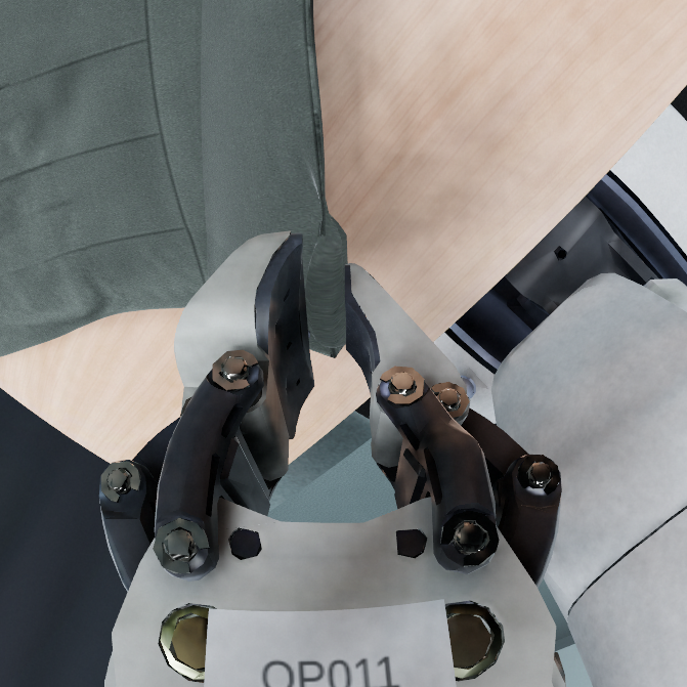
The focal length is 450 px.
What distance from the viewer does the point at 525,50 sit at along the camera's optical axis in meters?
0.170

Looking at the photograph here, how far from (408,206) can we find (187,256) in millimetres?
118

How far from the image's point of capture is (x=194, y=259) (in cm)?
22.5

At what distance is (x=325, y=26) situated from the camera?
0.558ft

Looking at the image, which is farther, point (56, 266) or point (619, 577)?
point (56, 266)

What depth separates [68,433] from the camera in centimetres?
35.7

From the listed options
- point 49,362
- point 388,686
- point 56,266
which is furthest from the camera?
point 49,362

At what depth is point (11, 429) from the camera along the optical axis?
0.996 metres

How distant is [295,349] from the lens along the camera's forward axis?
12.0 centimetres

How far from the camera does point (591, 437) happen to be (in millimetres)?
225

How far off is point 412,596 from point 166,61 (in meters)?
0.211

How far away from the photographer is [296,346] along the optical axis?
0.120 m

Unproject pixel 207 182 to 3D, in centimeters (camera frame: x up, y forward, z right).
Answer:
(7.3, 19.4, -6.4)

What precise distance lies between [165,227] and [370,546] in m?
0.199

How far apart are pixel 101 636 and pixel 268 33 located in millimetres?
1282

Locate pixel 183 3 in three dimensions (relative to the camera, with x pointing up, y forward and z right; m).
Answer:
(0.142, 0.146, -0.071)

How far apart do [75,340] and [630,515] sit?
36.4 cm

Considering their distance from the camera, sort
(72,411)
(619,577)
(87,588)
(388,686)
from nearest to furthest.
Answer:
(388,686), (619,577), (72,411), (87,588)

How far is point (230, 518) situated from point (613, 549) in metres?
0.216

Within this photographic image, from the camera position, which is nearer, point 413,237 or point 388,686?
point 388,686

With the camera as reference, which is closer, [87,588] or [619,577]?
[619,577]

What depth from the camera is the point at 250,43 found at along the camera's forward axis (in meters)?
0.122

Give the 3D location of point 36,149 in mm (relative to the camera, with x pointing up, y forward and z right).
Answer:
(104, 201, -179)
